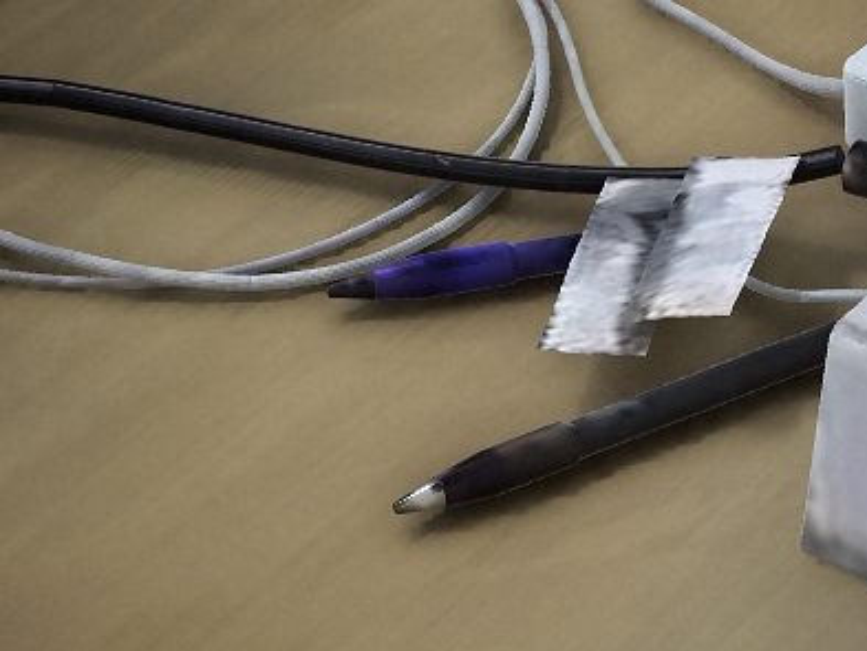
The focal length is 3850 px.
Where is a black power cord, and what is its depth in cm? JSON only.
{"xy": [448, 162], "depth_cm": 96.8}
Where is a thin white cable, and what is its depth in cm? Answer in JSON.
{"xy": [252, 270], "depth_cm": 94.9}
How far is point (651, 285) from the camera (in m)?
0.907
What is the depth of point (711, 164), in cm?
95.0
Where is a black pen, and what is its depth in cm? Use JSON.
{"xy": [612, 431], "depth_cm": 88.4}
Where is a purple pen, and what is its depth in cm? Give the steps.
Pixel: (526, 259)
Edges: (452, 249), (459, 293)
Size in pixels = sqrt((459 - 452)^2 + (293 - 249)^2) = 45 px
Actual size: about 1.1 cm
Distance = focal length * actual size / size in pixels = 3850 * 1.1 / 45 = 94.1 cm
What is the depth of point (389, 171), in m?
0.976
